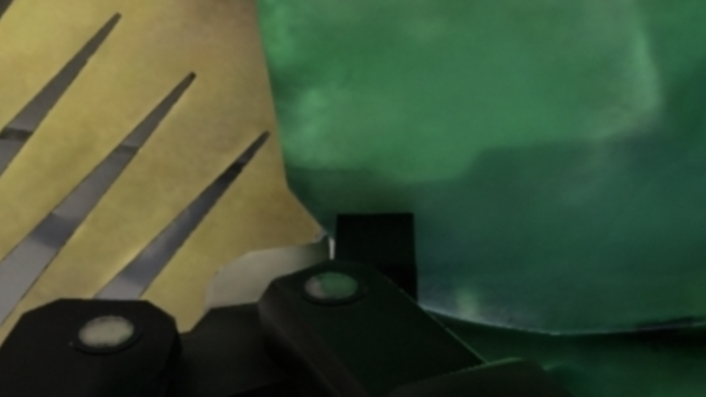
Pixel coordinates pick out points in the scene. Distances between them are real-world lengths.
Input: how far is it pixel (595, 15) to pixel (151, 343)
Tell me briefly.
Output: Straight-line distance, pixel (595, 15) to pixel (151, 343): 4.4cm.
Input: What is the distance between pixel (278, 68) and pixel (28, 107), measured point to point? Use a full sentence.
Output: Pixel (28, 107) lies at a distance from pixel (278, 68) of about 11.2cm.
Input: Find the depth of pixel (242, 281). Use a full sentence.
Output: Seen from the camera, pixel (242, 281) lies at a depth of 13.7cm.
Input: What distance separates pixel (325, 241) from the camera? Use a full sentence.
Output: The camera sees pixel (325, 241) at a depth of 14.3cm.
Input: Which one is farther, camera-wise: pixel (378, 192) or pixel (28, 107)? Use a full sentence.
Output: Depth comparison of pixel (378, 192) and pixel (28, 107): the farther is pixel (28, 107).
